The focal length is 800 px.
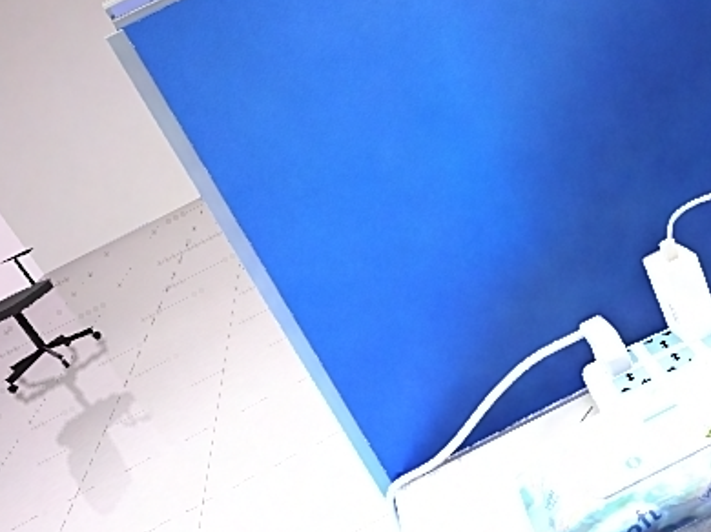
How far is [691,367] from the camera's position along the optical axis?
1.882 feet

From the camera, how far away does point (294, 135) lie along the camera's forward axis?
0.63m

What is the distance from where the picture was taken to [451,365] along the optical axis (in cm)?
69.1

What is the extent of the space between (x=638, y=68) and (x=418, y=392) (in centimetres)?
32.6

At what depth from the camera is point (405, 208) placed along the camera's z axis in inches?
25.72

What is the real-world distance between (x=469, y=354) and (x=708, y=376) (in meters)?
0.21

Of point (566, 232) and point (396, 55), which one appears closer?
point (396, 55)

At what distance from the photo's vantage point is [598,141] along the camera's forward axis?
647 millimetres

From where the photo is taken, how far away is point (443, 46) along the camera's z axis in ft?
2.04

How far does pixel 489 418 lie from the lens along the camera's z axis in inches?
27.84

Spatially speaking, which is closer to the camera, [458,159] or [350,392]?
[458,159]

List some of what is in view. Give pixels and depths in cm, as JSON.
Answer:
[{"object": "white power adapter", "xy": [671, 263], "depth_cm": 62.0}]

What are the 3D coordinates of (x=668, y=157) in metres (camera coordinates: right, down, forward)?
(0.262, -0.092, 0.653)

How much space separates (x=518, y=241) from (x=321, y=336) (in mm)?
183

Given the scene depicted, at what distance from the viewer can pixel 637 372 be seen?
2.089 feet

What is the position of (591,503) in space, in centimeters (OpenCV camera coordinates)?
(15.5, 15.7, 50.1)

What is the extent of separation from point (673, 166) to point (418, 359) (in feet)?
0.89
